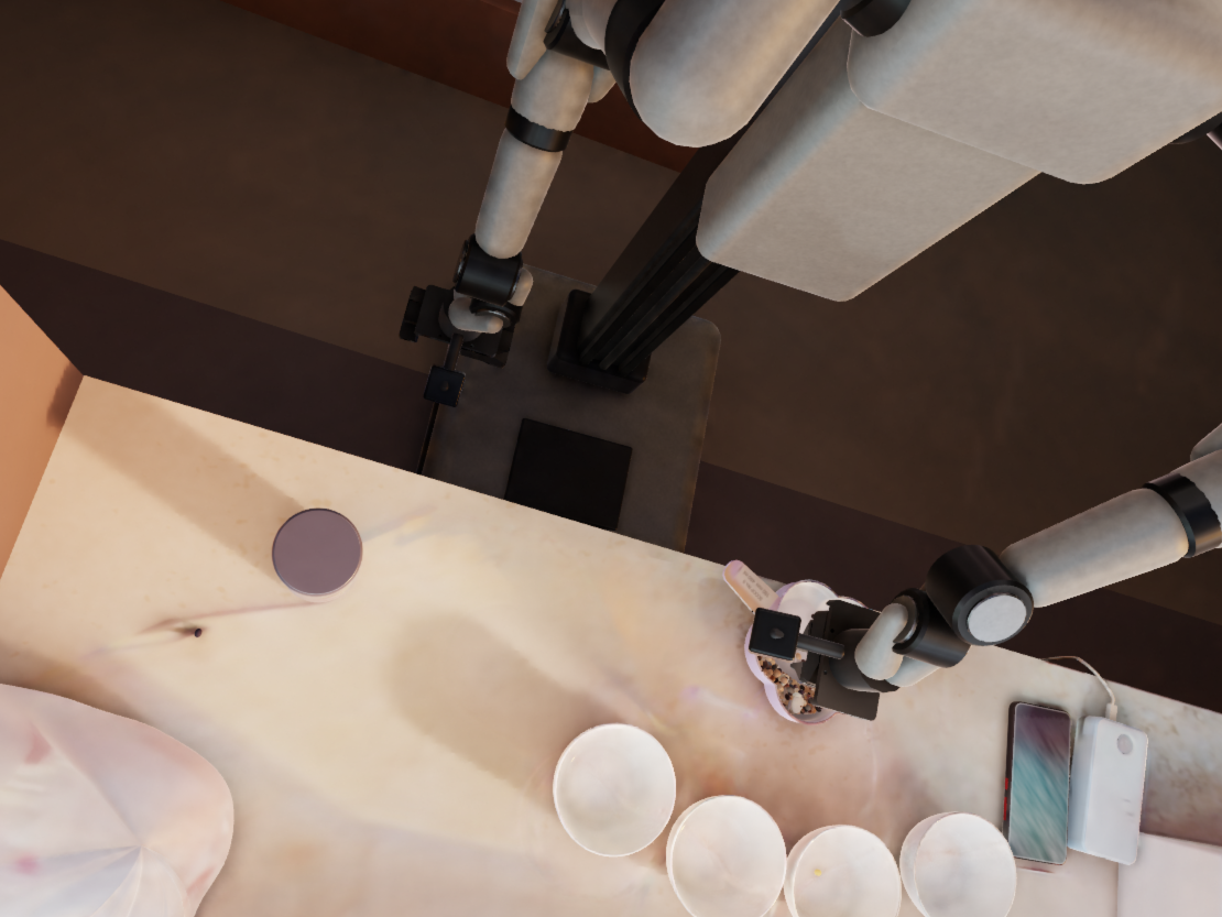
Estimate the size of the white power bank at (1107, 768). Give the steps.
Physical span ≈ 14.6 cm
Edges: (1099, 856), (1112, 719)
Apparent span = √((1112 - 1099)² + (856 - 719)²) = 138 px
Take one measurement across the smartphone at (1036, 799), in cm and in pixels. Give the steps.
Physical span ≈ 16.4 cm
Edges: (1033, 860), (1041, 705)
Apparent span = √((1041 - 1033)² + (860 - 705)²) = 155 px
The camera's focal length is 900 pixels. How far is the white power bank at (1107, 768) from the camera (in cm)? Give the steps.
Depth = focal length × physical span / apparent span = 900 × 14.6 / 138 = 95.2 cm
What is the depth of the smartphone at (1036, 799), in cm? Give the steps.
Depth = focal length × physical span / apparent span = 900 × 16.4 / 155 = 95.2 cm
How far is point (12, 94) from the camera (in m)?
1.620
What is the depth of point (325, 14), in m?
1.711
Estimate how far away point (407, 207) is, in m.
1.754
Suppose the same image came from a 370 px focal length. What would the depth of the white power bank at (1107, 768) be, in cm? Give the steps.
Depth = focal length × physical span / apparent span = 370 × 14.6 / 138 = 39.1 cm
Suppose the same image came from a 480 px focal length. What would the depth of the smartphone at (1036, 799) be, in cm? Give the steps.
Depth = focal length × physical span / apparent span = 480 × 16.4 / 155 = 50.8 cm
